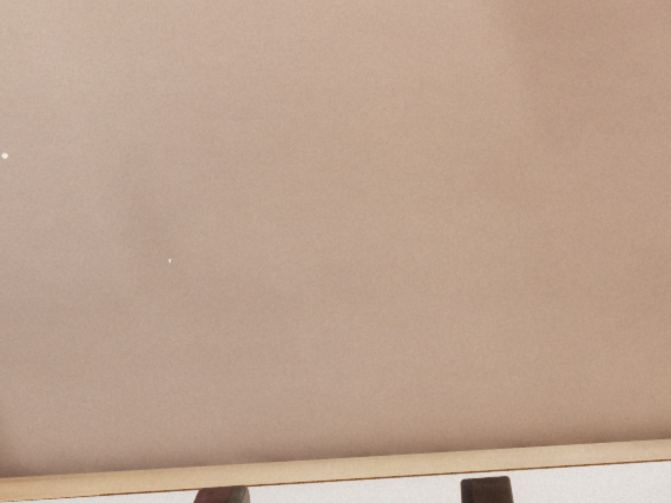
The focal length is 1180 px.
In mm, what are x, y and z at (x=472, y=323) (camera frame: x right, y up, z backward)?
(35, -19, -303)

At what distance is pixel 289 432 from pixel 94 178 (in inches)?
3.26

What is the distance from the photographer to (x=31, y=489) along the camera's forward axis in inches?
12.22

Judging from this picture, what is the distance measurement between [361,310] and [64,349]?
7.8cm

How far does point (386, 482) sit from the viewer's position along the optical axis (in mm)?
295

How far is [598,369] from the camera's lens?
0.30 m

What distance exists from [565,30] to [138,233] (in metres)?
0.12

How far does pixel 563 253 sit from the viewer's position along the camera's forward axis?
29.7 centimetres

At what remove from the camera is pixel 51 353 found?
0.31 meters

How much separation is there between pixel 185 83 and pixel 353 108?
1.63 inches

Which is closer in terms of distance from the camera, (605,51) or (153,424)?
(605,51)

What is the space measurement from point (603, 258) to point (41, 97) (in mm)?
145

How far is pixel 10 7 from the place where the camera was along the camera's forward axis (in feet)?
0.95

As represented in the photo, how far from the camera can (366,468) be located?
30.5 cm

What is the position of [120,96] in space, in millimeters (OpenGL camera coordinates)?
(-52, 38, -294)

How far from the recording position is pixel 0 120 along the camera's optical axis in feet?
0.97

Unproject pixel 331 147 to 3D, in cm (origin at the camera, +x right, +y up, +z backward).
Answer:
(-0.1, 2.6, -29.4)

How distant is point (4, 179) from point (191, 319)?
58 mm

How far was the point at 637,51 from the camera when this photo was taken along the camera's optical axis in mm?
284

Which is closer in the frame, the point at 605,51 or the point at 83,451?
the point at 605,51
